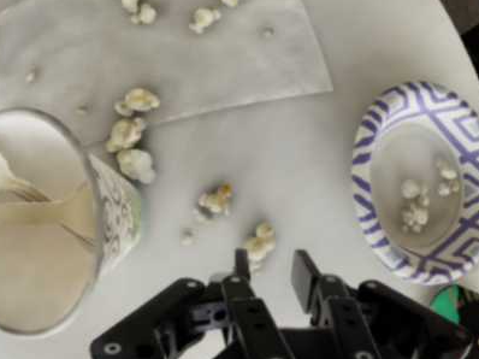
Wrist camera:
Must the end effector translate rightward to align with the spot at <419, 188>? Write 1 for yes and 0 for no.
1
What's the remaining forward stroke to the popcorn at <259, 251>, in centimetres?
about 1.9 centimetres
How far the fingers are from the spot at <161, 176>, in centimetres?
about 9.5 centimetres
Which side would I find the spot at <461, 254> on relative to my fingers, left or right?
right
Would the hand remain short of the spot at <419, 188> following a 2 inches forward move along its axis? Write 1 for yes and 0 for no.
0
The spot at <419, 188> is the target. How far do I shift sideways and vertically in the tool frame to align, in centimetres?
11.9 centimetres right and 4.2 centimetres up
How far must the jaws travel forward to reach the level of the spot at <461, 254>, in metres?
about 0.005 metres
